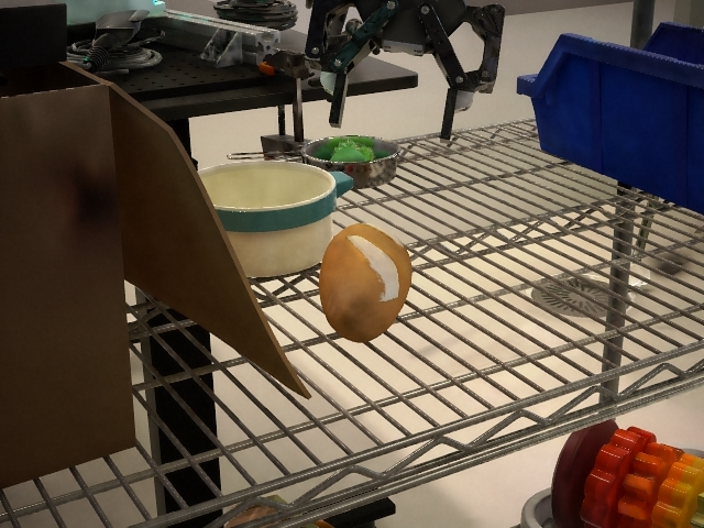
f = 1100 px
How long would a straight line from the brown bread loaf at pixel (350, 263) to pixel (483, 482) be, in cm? 119.9
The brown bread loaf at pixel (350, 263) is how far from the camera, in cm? 74.0
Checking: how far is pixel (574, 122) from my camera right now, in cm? 110.1
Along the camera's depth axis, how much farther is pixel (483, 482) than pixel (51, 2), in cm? 129.6
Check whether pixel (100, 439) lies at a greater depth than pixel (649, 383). no
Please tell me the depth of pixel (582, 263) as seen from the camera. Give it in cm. 87.7
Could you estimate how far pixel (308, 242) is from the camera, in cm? 85.3
